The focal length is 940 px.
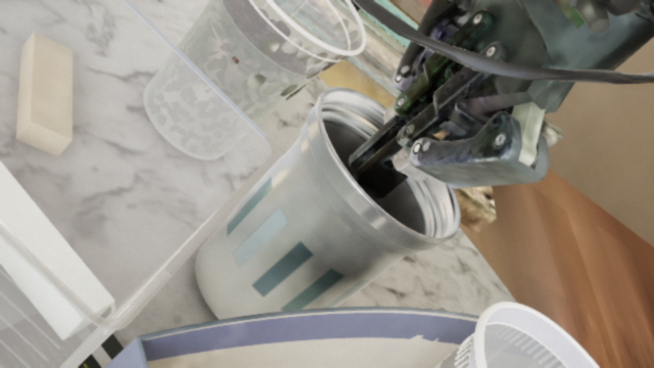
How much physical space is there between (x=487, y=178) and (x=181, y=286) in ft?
0.592

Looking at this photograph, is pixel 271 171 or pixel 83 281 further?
pixel 271 171

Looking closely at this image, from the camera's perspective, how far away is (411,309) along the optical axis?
411 mm

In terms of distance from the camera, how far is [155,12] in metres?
0.661

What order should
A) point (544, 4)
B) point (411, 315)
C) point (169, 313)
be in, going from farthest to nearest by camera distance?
point (169, 313) → point (411, 315) → point (544, 4)

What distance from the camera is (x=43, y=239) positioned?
1.381ft

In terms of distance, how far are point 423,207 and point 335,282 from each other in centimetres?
7.2

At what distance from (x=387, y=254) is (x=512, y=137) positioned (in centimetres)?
10.1

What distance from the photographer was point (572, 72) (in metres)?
0.296

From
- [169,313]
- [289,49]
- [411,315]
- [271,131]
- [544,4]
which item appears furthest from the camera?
[271,131]

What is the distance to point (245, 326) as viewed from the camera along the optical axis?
333 mm

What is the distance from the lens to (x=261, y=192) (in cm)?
48.3

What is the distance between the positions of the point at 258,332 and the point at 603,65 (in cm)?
18.7

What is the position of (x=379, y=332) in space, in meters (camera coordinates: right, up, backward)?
(0.023, -0.065, -0.412)

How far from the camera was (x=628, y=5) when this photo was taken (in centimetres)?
28.2

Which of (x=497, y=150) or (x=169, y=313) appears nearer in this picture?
(x=497, y=150)

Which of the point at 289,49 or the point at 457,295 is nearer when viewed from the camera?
the point at 289,49

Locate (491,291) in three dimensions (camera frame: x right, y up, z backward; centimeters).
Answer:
(13.2, -8.6, -75.0)

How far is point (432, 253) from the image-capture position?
28.47 inches

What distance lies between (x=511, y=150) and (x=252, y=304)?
6.68 inches

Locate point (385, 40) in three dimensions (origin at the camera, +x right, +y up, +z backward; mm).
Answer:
(57, 140, -914)

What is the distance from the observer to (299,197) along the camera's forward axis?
0.461 metres

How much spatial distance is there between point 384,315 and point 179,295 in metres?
0.140
